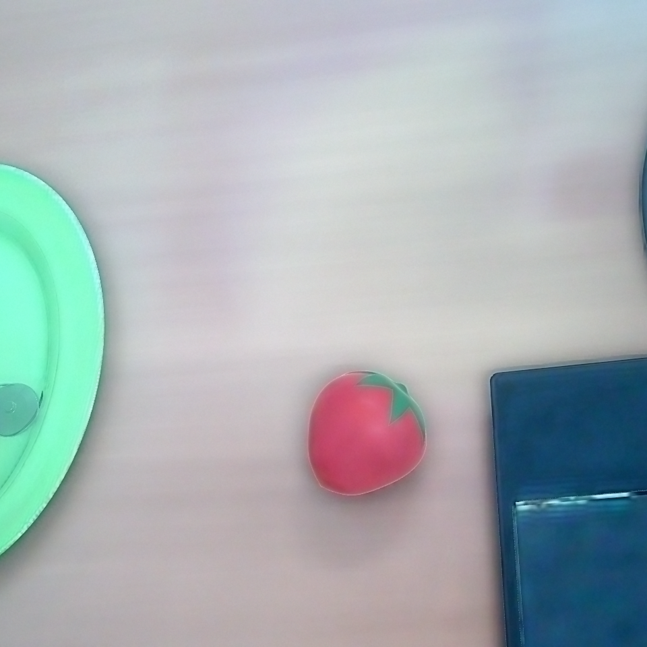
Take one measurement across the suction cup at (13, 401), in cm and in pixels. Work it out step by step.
Physical size ≈ 2.7 cm
Edge pixels: (3, 436), (20, 383)
Apparent size = √((20 − 3)² + (436 − 383)²) = 56 px
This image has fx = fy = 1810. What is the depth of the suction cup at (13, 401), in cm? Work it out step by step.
Distance = focal length × physical size ÷ apparent size = 1810 × 2.7 ÷ 56 = 87.3 cm
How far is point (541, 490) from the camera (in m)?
0.78
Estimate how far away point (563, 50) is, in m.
0.89
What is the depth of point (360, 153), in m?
0.89
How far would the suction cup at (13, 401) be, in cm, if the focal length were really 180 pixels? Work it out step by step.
Distance = focal length × physical size ÷ apparent size = 180 × 2.7 ÷ 56 = 8.7 cm
